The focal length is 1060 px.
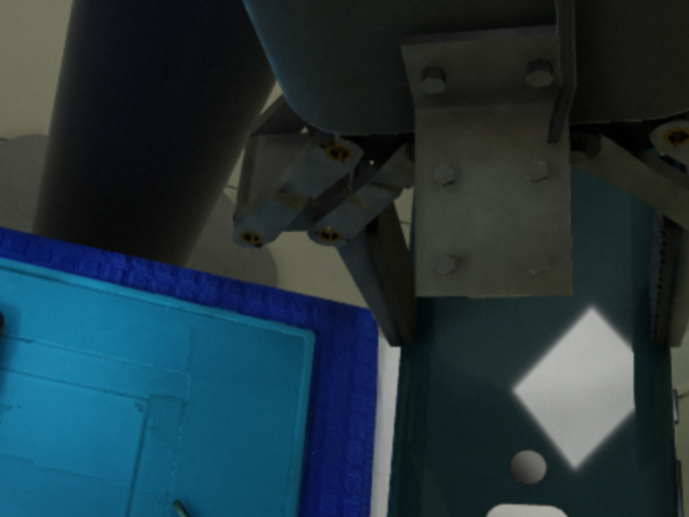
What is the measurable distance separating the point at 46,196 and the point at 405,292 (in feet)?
2.64

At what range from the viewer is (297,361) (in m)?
0.59

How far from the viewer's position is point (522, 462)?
0.29 meters

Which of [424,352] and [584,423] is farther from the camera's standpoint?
[424,352]

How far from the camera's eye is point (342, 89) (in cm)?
19.7

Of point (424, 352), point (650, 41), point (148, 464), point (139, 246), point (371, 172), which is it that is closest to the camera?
point (650, 41)

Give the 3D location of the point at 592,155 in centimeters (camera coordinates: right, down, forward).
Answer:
(4.9, -2.0, 21.4)

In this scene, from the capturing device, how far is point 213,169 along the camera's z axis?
93.2 cm

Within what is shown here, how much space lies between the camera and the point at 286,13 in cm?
18.1

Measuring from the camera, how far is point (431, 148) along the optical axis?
19.3 centimetres

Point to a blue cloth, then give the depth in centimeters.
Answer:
(353, 361), 60.4 centimeters

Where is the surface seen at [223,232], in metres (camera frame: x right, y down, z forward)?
(-0.170, -0.036, 1.487)

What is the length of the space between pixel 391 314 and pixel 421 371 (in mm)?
22

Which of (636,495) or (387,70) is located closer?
(387,70)

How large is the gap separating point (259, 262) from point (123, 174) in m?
0.58

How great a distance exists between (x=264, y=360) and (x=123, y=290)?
0.280 feet

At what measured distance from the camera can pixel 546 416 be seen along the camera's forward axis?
29.4cm

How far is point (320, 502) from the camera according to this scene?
558mm
